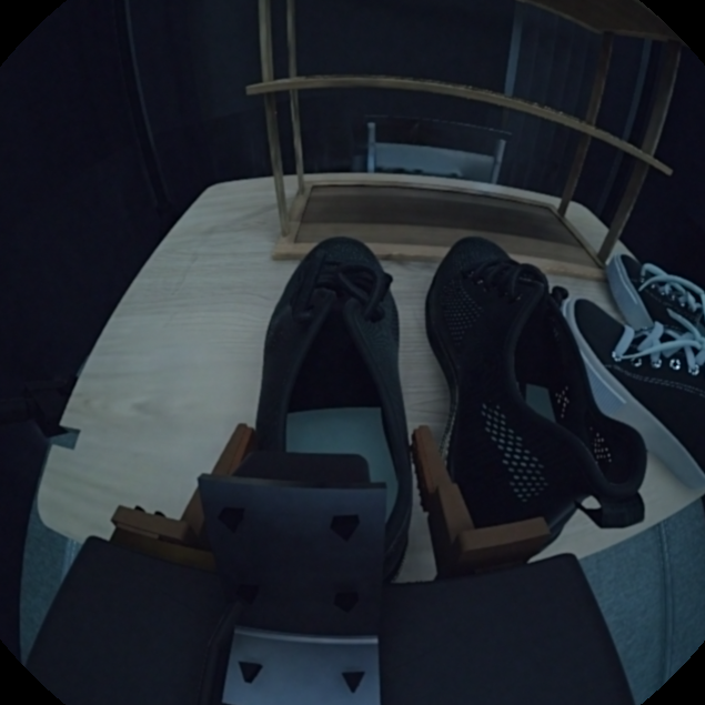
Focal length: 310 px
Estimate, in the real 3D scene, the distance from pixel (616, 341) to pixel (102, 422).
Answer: 439 mm
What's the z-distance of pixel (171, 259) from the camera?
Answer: 339 mm
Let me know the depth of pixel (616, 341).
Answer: 200 mm
